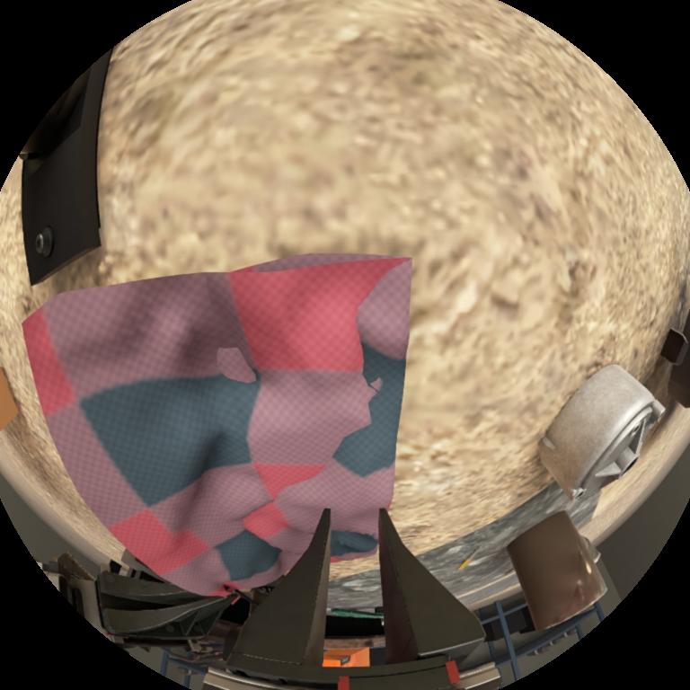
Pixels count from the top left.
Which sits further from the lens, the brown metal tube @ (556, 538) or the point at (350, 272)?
The brown metal tube @ (556, 538) is deeper.
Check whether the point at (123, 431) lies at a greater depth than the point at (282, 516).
No.
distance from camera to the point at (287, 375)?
It's roughly 10.3 cm from the lens.
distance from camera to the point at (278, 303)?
Looks like 8.6 cm.
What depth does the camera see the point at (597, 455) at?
Depth: 9.4 cm.
